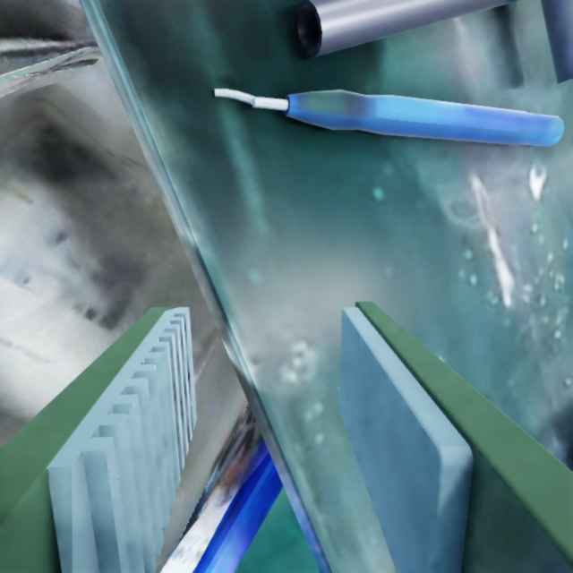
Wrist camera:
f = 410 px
Is it an upward or downward move in the gripper's image to point at the spot at pixel (x=383, y=109)?
up

How far is the spot at pixel (x=569, y=243) from the fingertips, broken down into sideways, up-down and forward-back in mm?
right 145 mm / up 8 mm / forward 108 mm

Move the end effector until it points at the spot at pixel (x=374, y=67) — how far in each direction, sideways and vertical in mm?
right 41 mm / up 76 mm

Which way should the end effector shift to line up with the spot at pixel (x=383, y=109), left or right?
right

What distance is the spot at pixel (x=374, y=67) from the camera at in mm?
about 147 mm

